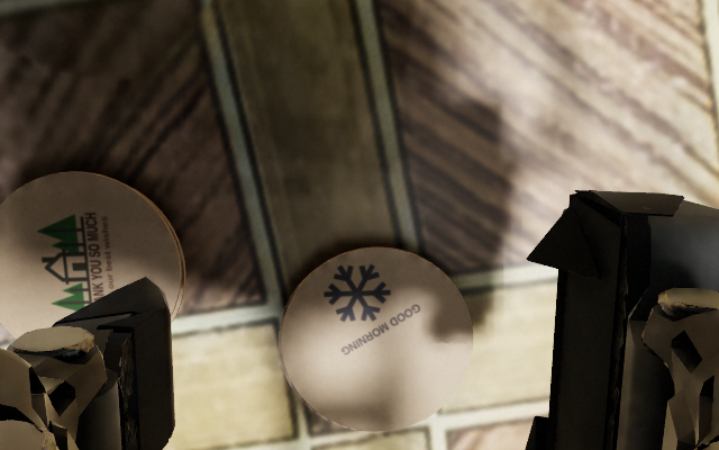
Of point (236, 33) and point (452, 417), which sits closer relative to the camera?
point (236, 33)

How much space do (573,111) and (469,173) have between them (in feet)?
0.106

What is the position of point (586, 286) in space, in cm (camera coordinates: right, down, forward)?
(3.0, 0.8, 9.2)

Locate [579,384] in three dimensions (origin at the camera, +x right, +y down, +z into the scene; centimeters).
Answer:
(3.0, 2.2, 9.5)

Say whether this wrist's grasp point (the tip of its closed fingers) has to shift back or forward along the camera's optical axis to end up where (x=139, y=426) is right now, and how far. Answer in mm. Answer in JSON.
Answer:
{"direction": "back", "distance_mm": 30}

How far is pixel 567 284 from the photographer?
99 millimetres

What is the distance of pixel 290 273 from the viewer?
197mm

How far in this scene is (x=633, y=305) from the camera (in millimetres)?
78

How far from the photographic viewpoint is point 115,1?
7.20 inches

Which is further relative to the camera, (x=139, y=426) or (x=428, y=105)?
(x=428, y=105)

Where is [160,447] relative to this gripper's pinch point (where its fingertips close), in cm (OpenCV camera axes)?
(-2.8, 1.3, -2.3)

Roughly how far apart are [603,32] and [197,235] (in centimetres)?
12.3

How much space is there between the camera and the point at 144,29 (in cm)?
18.4

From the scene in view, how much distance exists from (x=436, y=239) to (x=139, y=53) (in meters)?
0.094

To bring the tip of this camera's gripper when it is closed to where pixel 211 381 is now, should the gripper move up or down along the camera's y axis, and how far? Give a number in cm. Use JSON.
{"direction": "down", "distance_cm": 2.5}

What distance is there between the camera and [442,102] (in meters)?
0.188

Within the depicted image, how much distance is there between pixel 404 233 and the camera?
0.195 meters

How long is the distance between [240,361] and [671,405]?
0.158 m

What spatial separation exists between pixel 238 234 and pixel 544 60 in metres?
0.095

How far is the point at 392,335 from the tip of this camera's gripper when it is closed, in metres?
0.071

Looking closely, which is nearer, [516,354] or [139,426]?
[139,426]

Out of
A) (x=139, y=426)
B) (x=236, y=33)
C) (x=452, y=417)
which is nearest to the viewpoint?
(x=139, y=426)

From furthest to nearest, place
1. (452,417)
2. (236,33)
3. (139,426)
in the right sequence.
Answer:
(452,417)
(236,33)
(139,426)

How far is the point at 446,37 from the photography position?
0.607 feet

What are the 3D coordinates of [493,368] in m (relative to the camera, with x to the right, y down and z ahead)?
(0.039, 0.041, 0.203)

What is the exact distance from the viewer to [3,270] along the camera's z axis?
188 millimetres
